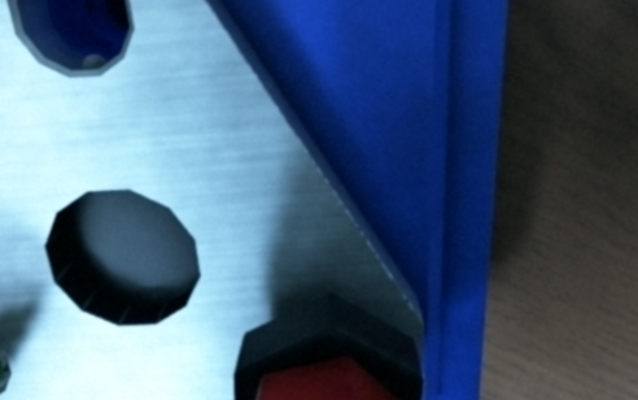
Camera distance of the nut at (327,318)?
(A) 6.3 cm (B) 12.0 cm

B

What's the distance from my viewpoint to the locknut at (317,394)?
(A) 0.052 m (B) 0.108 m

B

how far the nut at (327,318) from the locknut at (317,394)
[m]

0.017 m

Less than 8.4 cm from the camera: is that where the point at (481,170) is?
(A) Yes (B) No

B

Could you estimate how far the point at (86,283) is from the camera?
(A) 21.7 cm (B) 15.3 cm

B

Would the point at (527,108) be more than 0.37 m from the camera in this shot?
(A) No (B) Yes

A

